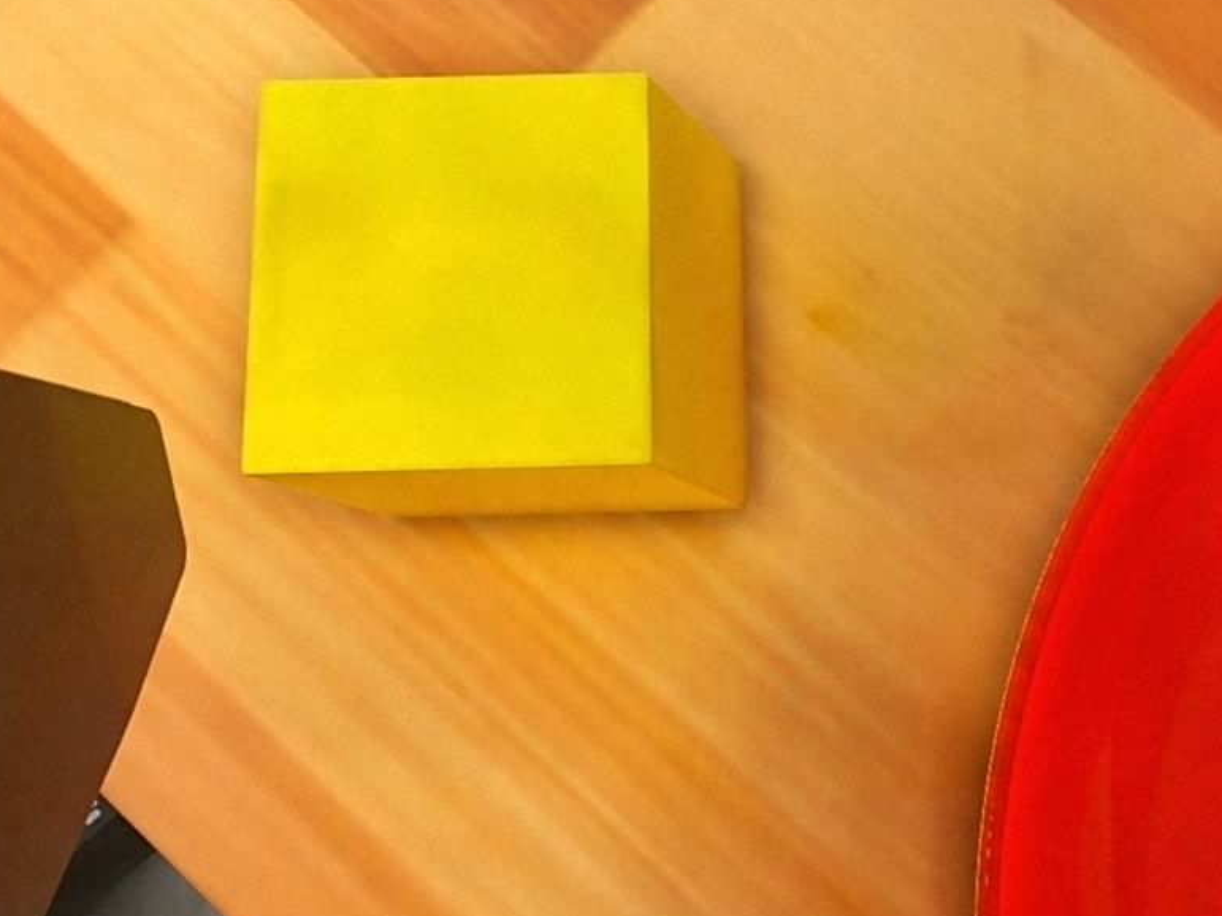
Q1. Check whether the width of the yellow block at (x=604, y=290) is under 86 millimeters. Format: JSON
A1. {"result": true}

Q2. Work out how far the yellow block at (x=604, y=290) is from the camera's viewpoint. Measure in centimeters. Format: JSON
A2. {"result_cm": 18.2}

